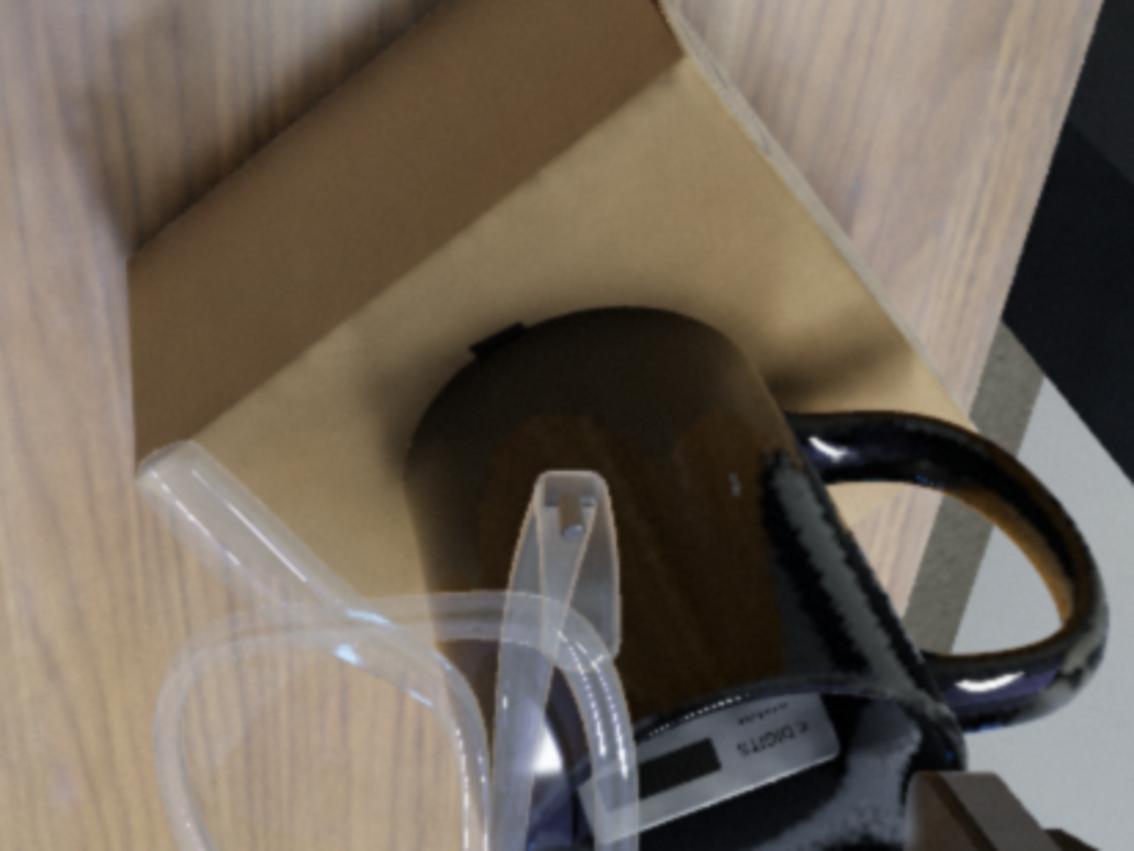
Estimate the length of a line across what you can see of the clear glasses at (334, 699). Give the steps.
Physical size ≈ 4.4 cm
Edges: (154, 699), (624, 699)
Apparent size = 624 − 154 = 470 px
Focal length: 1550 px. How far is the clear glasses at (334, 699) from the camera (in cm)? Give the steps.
Depth = focal length × physical size ÷ apparent size = 1550 × 4.4 ÷ 470 = 14.5 cm
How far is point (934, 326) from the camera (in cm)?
49.4
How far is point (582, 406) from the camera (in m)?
0.317
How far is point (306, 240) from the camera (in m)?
0.360
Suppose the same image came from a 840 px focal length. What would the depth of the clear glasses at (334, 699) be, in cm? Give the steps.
Depth = focal length × physical size ÷ apparent size = 840 × 4.4 ÷ 470 = 7.9 cm
